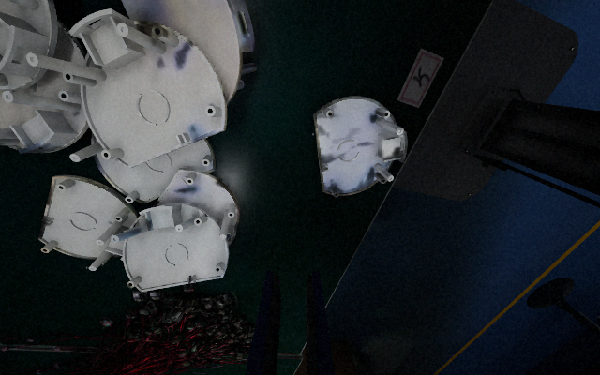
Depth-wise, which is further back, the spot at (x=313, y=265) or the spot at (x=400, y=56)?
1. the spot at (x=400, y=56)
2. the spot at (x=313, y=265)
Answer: 2
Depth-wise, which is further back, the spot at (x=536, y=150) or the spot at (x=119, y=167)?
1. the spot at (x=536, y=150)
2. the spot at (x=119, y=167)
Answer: 1
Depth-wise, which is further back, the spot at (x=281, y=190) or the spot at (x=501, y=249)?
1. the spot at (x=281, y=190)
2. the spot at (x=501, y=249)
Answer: 2
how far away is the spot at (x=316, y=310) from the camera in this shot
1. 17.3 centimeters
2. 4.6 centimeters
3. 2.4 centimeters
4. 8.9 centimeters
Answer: 4
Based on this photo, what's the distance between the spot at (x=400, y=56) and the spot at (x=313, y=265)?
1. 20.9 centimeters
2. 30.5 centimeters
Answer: 1
